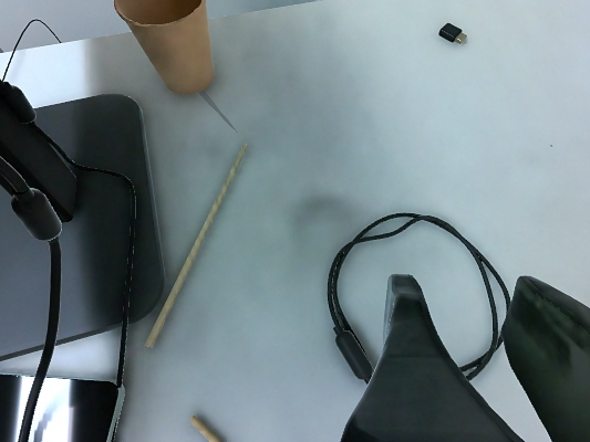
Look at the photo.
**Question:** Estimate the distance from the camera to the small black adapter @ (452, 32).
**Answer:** 41.9 cm

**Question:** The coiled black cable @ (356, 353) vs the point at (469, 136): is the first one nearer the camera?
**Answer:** yes

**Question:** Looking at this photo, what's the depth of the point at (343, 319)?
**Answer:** 29.4 cm

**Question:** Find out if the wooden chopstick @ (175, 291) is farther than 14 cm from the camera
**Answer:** yes

